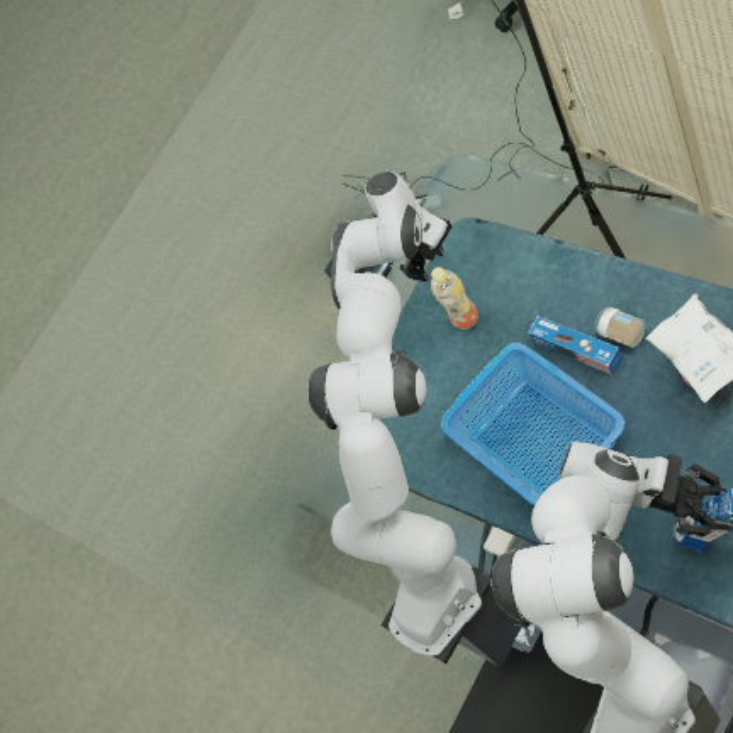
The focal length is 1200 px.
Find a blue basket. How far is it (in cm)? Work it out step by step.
Position in the image: (523, 487)
Endpoints: (493, 473), (571, 376)
Apparent size = sqrt((571 - 493)^2 + (473 - 376)^2) = 124 px
True size ≈ 27.5 cm
Depth = focal length * true size / apparent size = 1200 * 27.5 / 124 = 266.1 cm
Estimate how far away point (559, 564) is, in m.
1.803
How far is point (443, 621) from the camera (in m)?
2.525
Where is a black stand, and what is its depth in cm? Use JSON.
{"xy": [582, 189], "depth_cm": 337.4}
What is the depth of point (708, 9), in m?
2.776
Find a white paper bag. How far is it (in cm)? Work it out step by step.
Position in the image: (686, 340)
Endpoints: (673, 315), (731, 379)
Apparent size = sqrt((731 - 673)^2 + (379 - 315)^2) = 86 px
True size ≈ 18.6 cm
Depth = focal length * true size / apparent size = 1200 * 18.6 / 86 = 259.5 cm
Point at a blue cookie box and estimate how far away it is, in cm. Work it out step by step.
Position in the image: (598, 350)
Endpoints: (531, 327), (620, 362)
Apparent size = sqrt((620 - 531)^2 + (362 - 327)^2) = 96 px
True size ≈ 22.3 cm
Depth = focal length * true size / apparent size = 1200 * 22.3 / 96 = 278.8 cm
